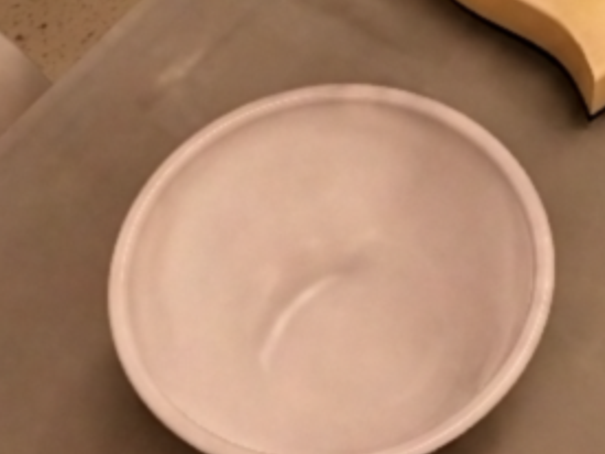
As for the point at (x=511, y=241) and the point at (x=139, y=128), the farther away is the point at (x=139, y=128).
Measured from the camera, the point at (x=548, y=9) is 0.435 meters away.
The distance between the lens and the white bowl at (x=394, y=333) is 0.399 meters.
The point at (x=300, y=353) appears at a camera distance of 0.401 meters.
